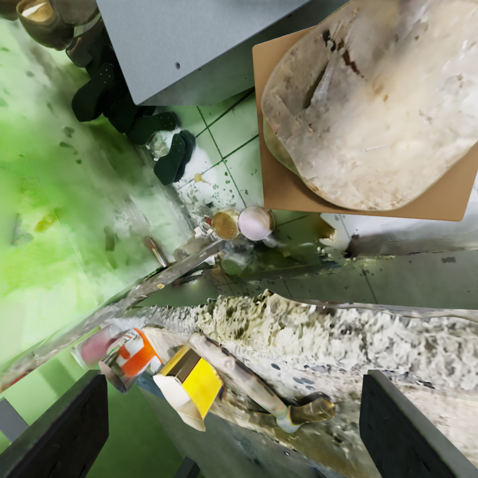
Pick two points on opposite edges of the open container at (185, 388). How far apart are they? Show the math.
Real span ≈ 9.1 cm
Edge pixels: (167, 362), (210, 406)
Span in pixels = √((210 - 167)² + (406 - 362)²) = 62 px
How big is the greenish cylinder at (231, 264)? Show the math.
Real span ≈ 10.8 cm
Edge pixels: (225, 272), (243, 252)
Span in pixels = √((243 - 225)² + (272 - 252)²) = 27 px
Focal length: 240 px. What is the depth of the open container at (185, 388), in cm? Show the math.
Distance from the camera = focal length · real span / span in pixels = 240 · 9.1 / 62 = 35.2 cm
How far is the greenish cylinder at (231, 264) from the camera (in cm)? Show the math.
Distance from the camera = focal length · real span / span in pixels = 240 · 10.8 / 27 = 96.0 cm
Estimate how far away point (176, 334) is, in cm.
39.2
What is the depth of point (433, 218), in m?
0.282
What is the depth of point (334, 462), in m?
0.314
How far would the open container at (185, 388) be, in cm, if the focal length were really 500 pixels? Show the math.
Distance from the camera = focal length · real span / span in pixels = 500 · 9.1 / 62 = 73.4 cm
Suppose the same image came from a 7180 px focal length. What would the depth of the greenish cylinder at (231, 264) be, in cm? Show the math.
Distance from the camera = focal length · real span / span in pixels = 7180 · 10.8 / 27 = 2872.0 cm
